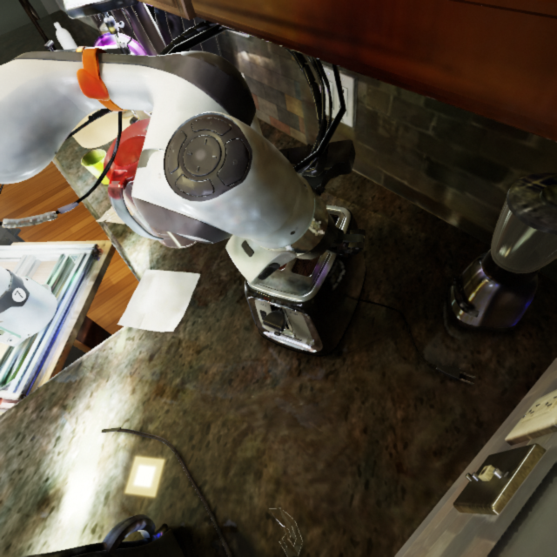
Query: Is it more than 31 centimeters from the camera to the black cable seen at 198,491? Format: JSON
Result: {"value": true}
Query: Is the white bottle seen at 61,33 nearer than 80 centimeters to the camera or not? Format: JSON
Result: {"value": false}
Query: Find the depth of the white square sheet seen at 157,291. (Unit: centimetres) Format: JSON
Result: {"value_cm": 80.0}
